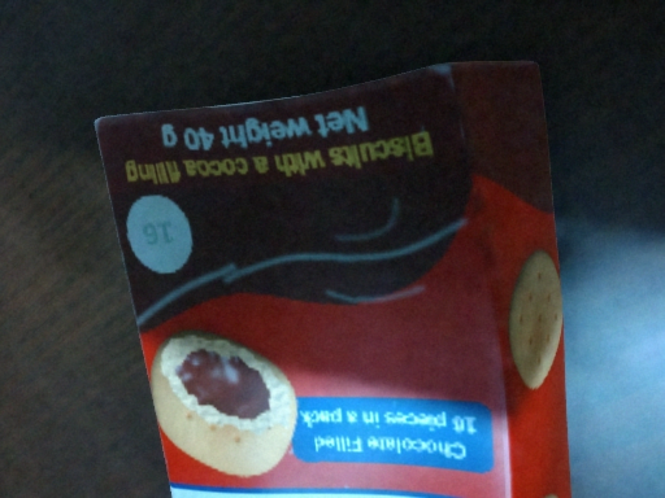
Question: Between the red biscuit box located at 257,280 and pixel 385,43, what's the distance? A rough figure will do.
Answer: Around 2 inches, point to point.

Question: What is the distance between the camera and the red biscuit box located at 257,280? A rough figure will do.
Answer: Depth: 3 inches.

Question: How far does the camera sit from pixel 485,126? A rough figure will do.
Answer: It's 3 inches away.

Question: Which one is more in the foreground, pixel 385,43 or pixel 57,221?
Answer: Pixel 385,43 is closer to the camera.

Question: distance camera pixel 30,288
A rough figure will do.
Answer: Its depth is about 6 inches.

Question: Of pixel 650,355 and pixel 240,471, which has the smaller depth?
Answer: Going with pixel 240,471.

Question: Checking: how far is pixel 522,424 from my camera right now? A rough figure will do.
Answer: About 3 inches.

Question: Estimate, in the real 3D scene, the distance from pixel 650,355 to pixel 30,288. A rough figure will do.
Answer: It's about 6 inches.

